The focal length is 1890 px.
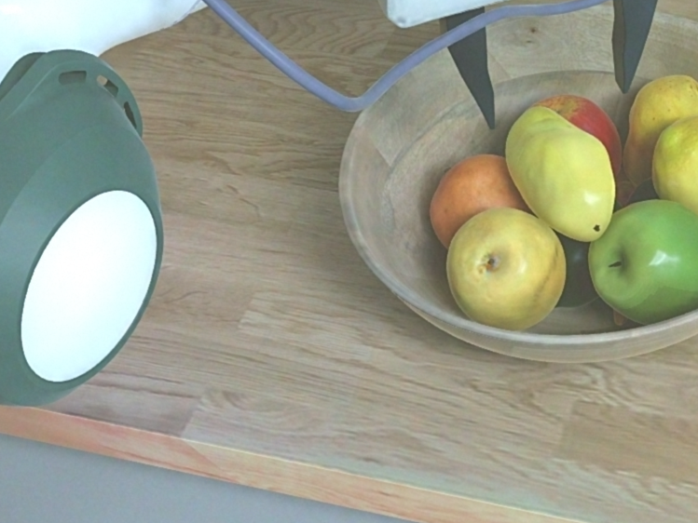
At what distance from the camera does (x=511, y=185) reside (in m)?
1.256

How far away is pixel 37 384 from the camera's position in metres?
0.629

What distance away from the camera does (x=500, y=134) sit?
4.449ft

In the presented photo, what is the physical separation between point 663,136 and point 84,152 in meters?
0.658

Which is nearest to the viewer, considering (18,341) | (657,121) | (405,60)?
(18,341)

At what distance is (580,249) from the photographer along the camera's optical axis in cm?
123.6

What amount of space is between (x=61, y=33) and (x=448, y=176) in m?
0.635

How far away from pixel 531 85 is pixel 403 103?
0.103 m

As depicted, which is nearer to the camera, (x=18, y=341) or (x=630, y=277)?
(x=18, y=341)

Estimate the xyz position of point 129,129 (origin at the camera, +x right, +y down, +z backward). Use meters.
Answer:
(-0.075, -0.045, -0.647)

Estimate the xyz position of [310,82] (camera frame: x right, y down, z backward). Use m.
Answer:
(-0.014, -0.064, -0.677)

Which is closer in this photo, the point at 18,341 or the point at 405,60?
the point at 18,341

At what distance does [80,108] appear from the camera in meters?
0.629

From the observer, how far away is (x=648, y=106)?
4.184 ft

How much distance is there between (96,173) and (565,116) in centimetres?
70.7

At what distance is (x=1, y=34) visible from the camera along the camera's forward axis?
64.4cm

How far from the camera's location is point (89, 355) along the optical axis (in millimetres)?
640
